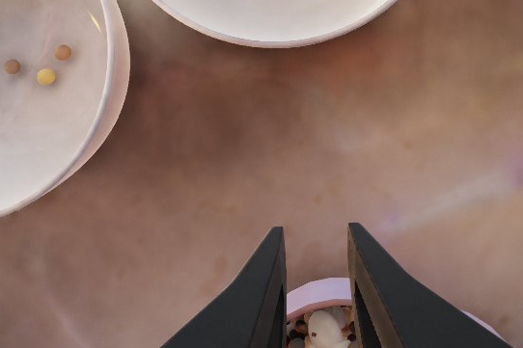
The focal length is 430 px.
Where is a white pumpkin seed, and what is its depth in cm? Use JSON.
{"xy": [326, 324], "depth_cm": 17.5}
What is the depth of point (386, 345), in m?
0.069
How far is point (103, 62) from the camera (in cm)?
19.0
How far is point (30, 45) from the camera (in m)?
0.192
